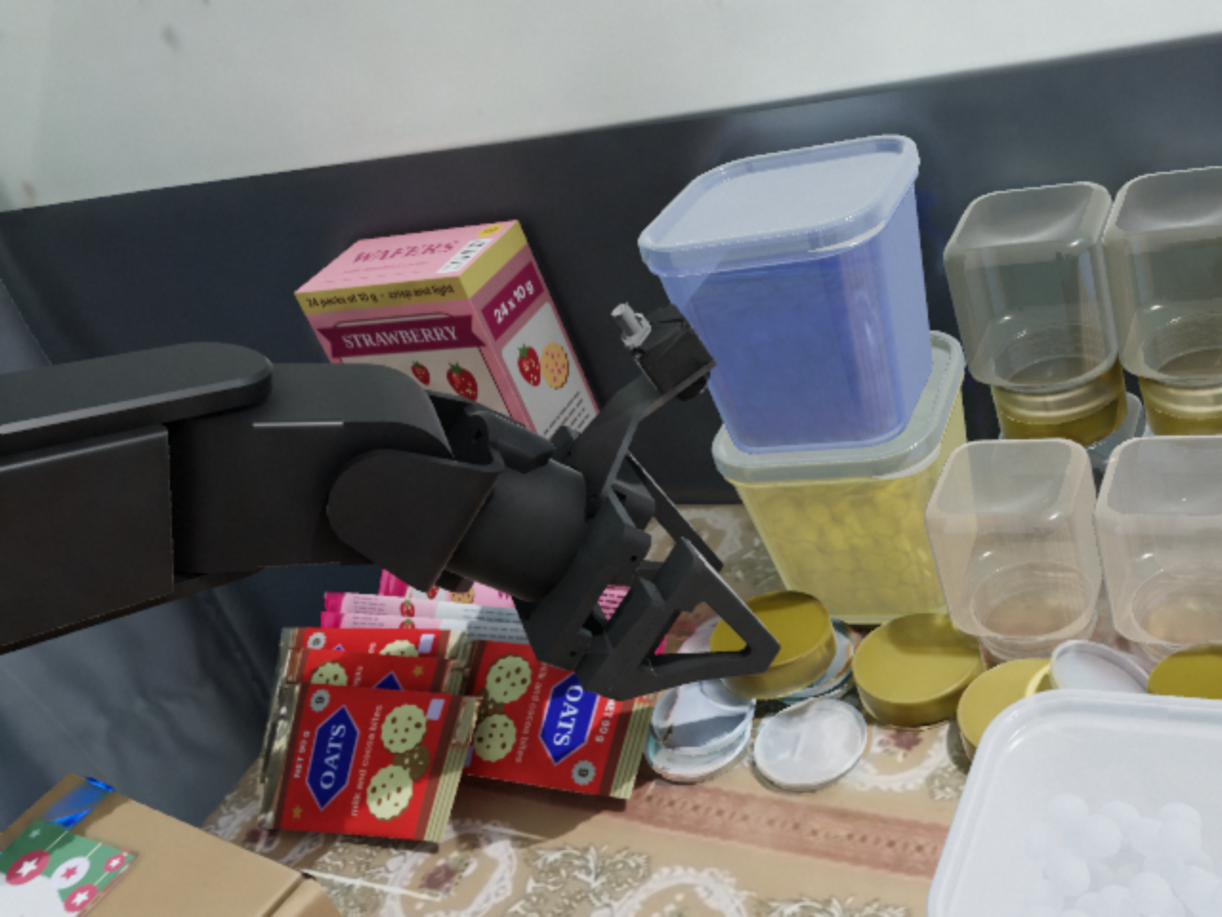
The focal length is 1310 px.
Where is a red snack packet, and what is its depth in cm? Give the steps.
Pixel: (363, 751)
Endpoints: (364, 834), (376, 688)
Span in the image = √((376 − 364)² + (834 − 688)²) = 146 px
Actual span ≈ 7.0 cm
Depth = focal length × actual span / span in the image = 1310 × 7.0 / 146 = 62.8 cm
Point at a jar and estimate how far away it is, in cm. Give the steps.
Pixel: (1028, 276)
Endpoints: (1026, 189), (1032, 393)
Span in the image = √((1032 − 1026)² + (393 − 189)²) = 204 px
Actual span ≈ 8.7 cm
Depth = focal length × actual span / span in the image = 1310 × 8.7 / 204 = 55.9 cm
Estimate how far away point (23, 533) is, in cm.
39.9
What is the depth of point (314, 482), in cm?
46.1
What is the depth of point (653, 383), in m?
0.51
